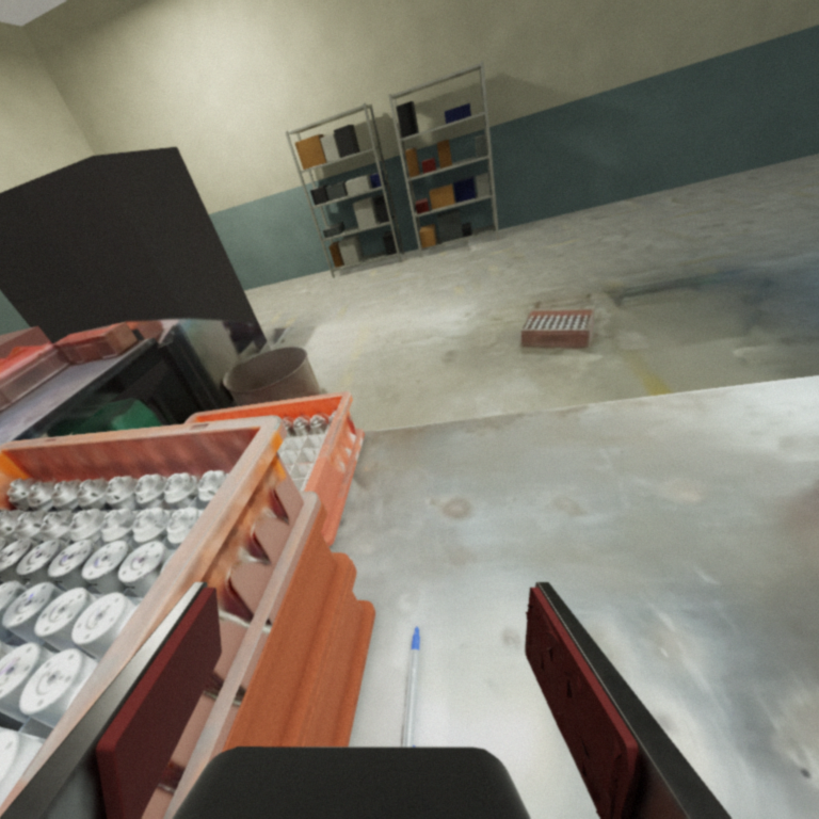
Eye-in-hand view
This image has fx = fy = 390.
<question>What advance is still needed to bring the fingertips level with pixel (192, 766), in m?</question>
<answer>For the fingertips to be even with pixel (192, 766), the arm must advance 0.120 m.</answer>
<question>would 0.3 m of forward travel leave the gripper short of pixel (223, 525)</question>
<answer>No.</answer>
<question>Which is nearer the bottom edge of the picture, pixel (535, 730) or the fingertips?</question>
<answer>Pixel (535, 730) is closer to the bottom edge than the fingertips.</answer>
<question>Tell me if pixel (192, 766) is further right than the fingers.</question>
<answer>No.</answer>
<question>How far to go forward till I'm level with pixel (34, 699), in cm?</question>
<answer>Measured along the approach axis, the fingertips are short of pixel (34, 699) by 11.8 cm.</answer>
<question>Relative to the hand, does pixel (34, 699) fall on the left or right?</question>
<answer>From the hand's current position, pixel (34, 699) is to the left.</answer>
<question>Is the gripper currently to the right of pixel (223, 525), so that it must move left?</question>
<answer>Yes.</answer>
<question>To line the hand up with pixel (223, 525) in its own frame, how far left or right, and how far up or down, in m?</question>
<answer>To line the gripper up with pixel (223, 525) in its own frame, it should move 0.116 m to the left and 0.065 m down.</answer>
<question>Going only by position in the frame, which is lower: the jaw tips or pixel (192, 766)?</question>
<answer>In the frame, pixel (192, 766) appears lower than the jaw tips.</answer>
